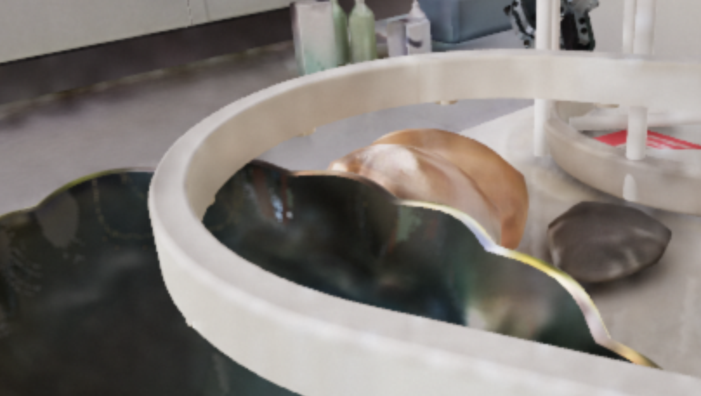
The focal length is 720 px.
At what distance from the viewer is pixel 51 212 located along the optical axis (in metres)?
0.295

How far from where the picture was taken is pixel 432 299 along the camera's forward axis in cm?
25.4

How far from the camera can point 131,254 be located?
0.305 m

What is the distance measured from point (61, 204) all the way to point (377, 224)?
131mm

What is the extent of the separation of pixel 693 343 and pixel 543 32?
0.699 feet

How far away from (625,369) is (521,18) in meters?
0.497

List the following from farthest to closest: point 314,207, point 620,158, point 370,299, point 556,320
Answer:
point 620,158 → point 314,207 → point 370,299 → point 556,320

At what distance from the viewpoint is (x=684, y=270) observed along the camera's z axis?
13.38 inches

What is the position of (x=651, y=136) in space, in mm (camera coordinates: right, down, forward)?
(205, -42, 481)

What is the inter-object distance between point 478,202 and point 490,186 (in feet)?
0.161

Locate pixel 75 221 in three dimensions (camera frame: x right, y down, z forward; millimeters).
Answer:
(-114, 10, 302)

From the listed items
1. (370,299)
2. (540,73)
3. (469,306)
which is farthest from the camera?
(540,73)

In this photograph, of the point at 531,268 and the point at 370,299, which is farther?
the point at 370,299

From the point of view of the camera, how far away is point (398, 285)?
0.871 feet

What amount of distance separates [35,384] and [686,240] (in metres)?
0.305

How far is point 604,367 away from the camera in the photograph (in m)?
0.140

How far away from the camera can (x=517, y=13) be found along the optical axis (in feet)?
1.966

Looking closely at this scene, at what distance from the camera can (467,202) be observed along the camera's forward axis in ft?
0.955

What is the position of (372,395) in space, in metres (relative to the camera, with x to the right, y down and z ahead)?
(0.005, 0.044, 0.161)

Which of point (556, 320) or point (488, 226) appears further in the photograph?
point (488, 226)

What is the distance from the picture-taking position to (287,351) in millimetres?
169

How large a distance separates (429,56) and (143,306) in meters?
0.183
